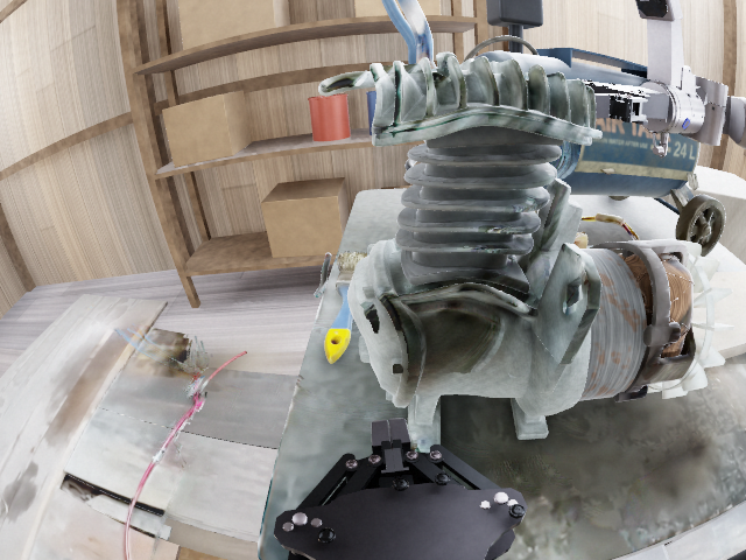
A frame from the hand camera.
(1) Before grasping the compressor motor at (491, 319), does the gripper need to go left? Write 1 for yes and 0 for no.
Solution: 0
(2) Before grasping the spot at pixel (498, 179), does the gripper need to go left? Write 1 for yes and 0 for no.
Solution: 0
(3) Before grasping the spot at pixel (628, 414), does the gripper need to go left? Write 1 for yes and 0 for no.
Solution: 0
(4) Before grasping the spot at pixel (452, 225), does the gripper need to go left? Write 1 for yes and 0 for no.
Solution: 0
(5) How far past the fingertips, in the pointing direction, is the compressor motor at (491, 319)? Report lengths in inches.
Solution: Around 1.2 in to go.
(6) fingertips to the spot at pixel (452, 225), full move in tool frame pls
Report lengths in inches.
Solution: It's 1.4 in to the right, 3.7 in up and 1.4 in forward in the gripper's frame.
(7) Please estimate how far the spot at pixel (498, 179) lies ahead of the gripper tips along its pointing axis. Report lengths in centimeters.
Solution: 2.7 cm from the fingertips.
